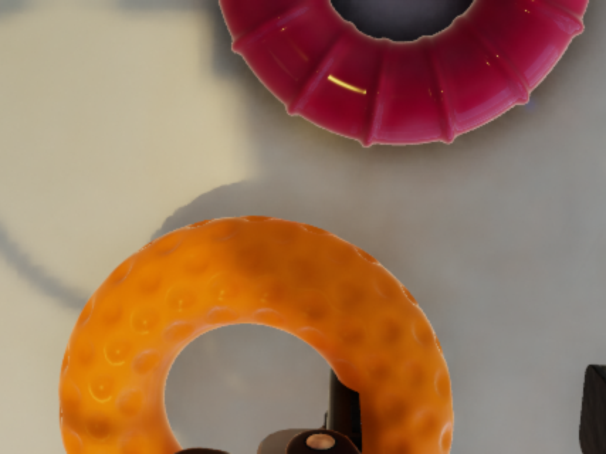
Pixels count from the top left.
[INFO] sensor-to-magenta toy @ (325, 64) distance: 167 mm
[INFO] more remote of the orange ring @ (371, 345) and the point at (498, 424): The point at (498, 424)
[INFO] the point at (568, 298) depth from viewpoint: 200 mm
[INFO] farther one between the point at (270, 275) and the point at (503, 309): The point at (503, 309)
[INFO] deeper object, the point at (301, 142) vs the point at (216, 260): The point at (301, 142)
[INFO] depth reading for the point at (390, 281): 146 mm
[INFO] distance between the magenta toy @ (325, 64) and the point at (216, 260): 57 mm
